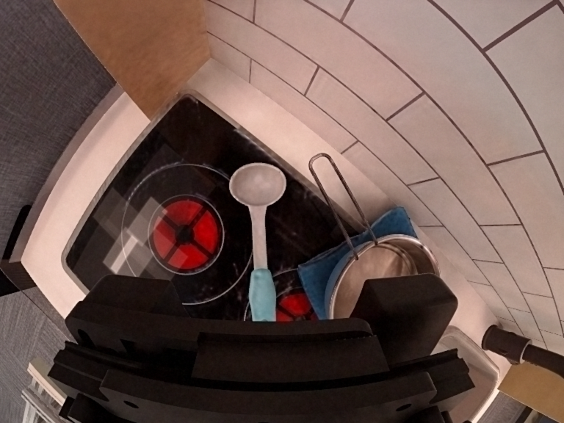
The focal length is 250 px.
The silver pot at (350, 285) sits 18.4 cm from the camera.
The point at (552, 259) has a depth from the camera of 9.0 cm.
From where the picture was taken, the point at (518, 84) is about 5.2 cm away.
The point at (56, 150) lies at roughly 21.2 cm from the camera.
Relative to the camera, the point at (314, 50) sits at a depth of 11.6 cm.
